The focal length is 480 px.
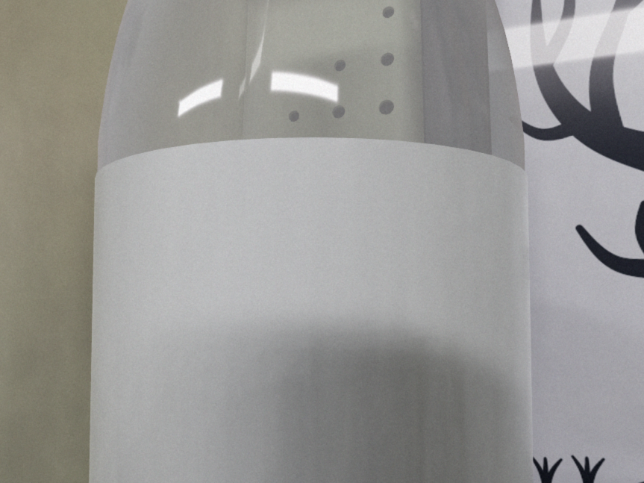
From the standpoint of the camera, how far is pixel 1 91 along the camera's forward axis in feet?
0.250

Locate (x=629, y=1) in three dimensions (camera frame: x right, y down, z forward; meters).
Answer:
(0.073, -0.057, 0.118)

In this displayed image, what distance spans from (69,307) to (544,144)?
0.368 feet

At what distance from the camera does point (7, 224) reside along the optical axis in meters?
0.076

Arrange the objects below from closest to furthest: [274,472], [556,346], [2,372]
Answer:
[274,472] < [2,372] < [556,346]

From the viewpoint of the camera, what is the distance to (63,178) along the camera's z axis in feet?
0.285

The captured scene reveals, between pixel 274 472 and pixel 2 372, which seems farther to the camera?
pixel 2 372

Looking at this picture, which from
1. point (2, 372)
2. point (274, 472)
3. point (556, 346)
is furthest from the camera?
point (556, 346)

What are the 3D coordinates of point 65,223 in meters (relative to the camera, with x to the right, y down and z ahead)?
(-0.047, -0.003, 0.087)

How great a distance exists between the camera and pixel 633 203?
11.4cm

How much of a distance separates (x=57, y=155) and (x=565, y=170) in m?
0.111

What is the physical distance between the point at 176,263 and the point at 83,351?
0.057 m

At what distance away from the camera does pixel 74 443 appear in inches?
3.46

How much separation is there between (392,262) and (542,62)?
102 mm

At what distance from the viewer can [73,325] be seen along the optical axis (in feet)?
0.290

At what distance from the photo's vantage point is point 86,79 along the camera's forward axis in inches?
3.65

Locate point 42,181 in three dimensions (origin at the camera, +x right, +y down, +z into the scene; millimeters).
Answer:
(-49, -10, 83)

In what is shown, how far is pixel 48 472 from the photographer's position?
0.271 ft

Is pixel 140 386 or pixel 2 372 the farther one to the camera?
pixel 2 372

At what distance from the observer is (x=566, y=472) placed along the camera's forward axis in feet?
0.367

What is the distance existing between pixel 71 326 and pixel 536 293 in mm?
103

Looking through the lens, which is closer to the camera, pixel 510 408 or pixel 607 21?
pixel 510 408
